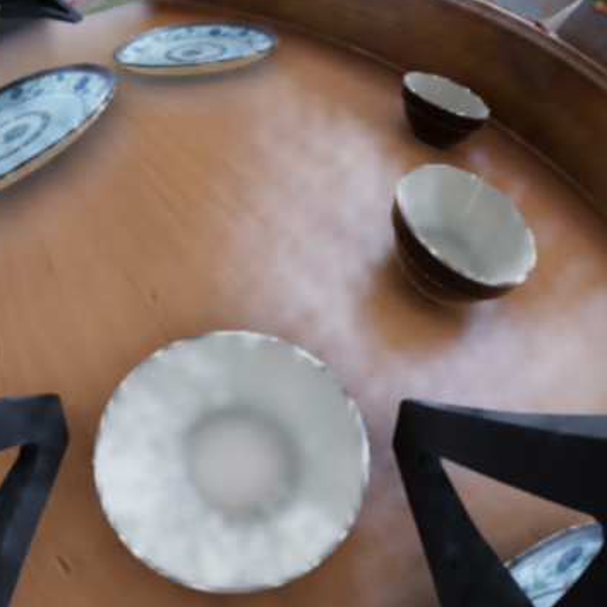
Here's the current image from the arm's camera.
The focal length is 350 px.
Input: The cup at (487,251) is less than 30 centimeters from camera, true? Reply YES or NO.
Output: YES.
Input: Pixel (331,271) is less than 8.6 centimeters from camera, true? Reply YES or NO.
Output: NO.
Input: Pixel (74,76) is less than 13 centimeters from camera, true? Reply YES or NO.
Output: NO.
